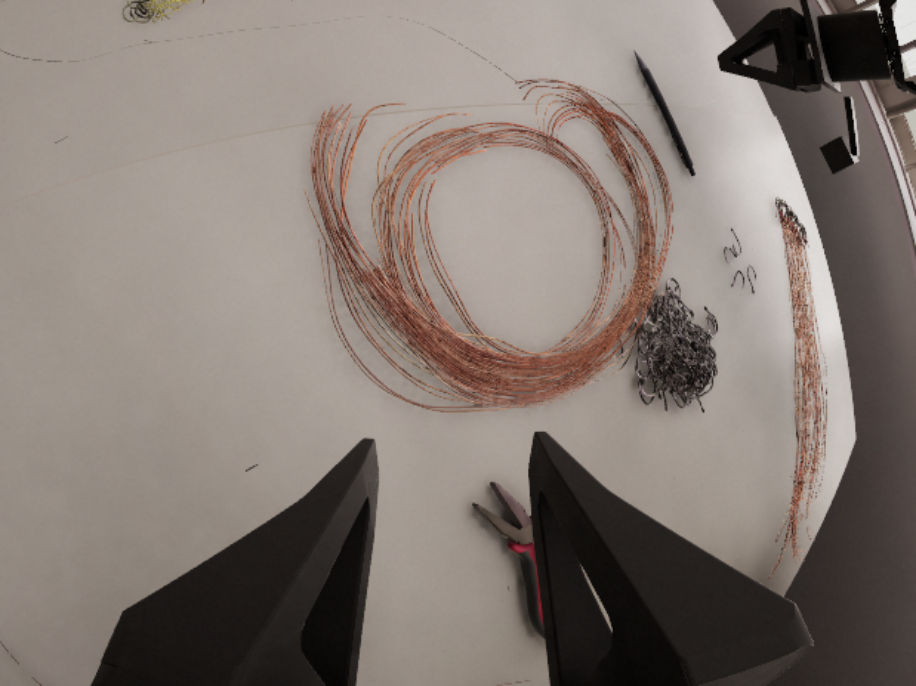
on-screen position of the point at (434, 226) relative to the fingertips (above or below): above
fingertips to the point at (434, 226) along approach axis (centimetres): 15.7
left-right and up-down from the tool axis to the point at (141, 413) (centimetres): left 13.4, then down 2.9
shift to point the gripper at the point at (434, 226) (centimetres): left 1.1, then up 1.2
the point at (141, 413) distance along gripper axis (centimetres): 4.1
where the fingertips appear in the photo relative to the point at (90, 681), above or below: above
